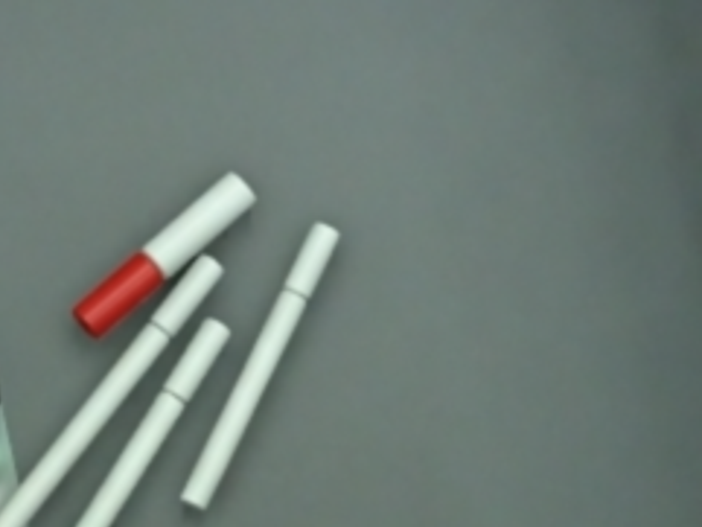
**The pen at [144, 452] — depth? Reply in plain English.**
About 1.76 m from the camera.

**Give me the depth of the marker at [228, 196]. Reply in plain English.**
The depth is 1.77 m.

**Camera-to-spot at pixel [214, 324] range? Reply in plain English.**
1.77 m.

